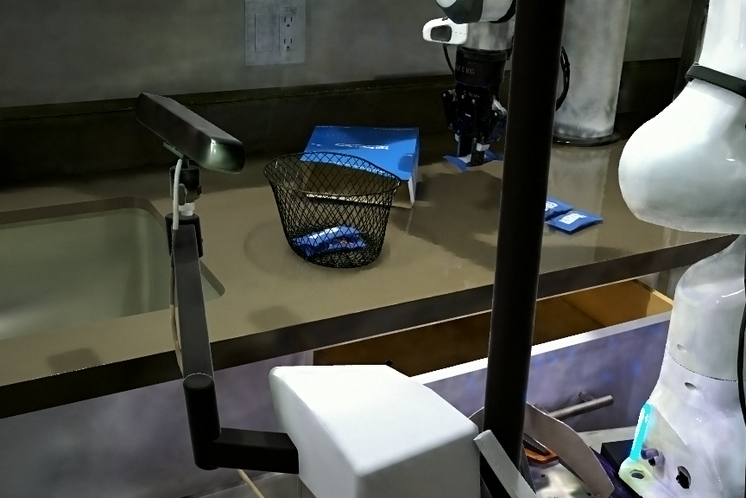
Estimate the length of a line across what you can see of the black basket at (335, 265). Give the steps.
True span ≈ 15.8 cm
Edge pixels: (272, 191), (386, 225)
Apparent span = √((386 − 272)² + (225 − 191)²) = 119 px
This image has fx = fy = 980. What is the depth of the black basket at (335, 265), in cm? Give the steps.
Distance = focal length × true span ÷ apparent span = 980 × 15.8 ÷ 119 = 130.1 cm
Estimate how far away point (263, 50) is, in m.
1.689
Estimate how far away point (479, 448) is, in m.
0.638
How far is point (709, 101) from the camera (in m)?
0.895
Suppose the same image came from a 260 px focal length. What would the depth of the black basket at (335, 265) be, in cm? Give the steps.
Distance = focal length × true span ÷ apparent span = 260 × 15.8 ÷ 119 = 34.5 cm
